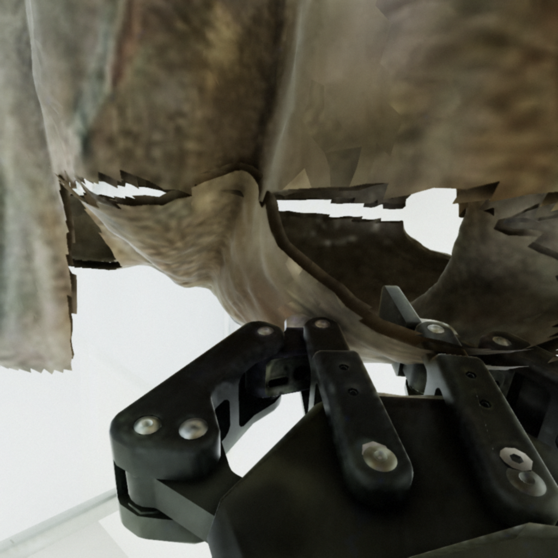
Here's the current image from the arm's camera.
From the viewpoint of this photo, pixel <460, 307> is 16.3 centimeters away.
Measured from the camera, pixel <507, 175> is 8.7 centimeters away.
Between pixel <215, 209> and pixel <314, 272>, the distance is 5.6 centimeters.
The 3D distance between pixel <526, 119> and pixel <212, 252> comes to 14.1 centimeters.
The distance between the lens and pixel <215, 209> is 16.0 centimeters.
